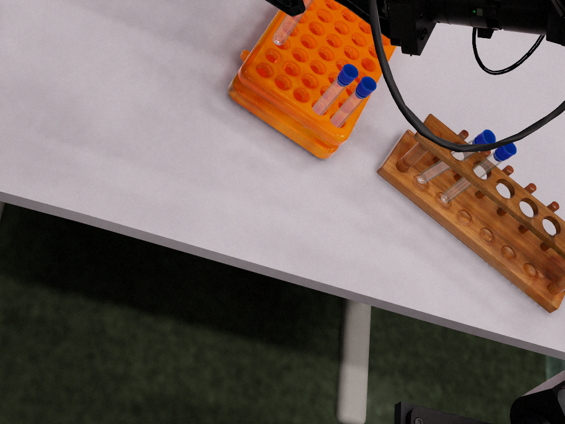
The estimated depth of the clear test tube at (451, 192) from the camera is 98.5cm.
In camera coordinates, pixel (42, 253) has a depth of 143.7cm.
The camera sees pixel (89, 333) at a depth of 141.1cm.
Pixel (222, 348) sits 148.7cm from the camera.
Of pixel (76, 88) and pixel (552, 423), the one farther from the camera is pixel (76, 88).
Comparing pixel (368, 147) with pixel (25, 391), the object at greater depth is pixel (25, 391).
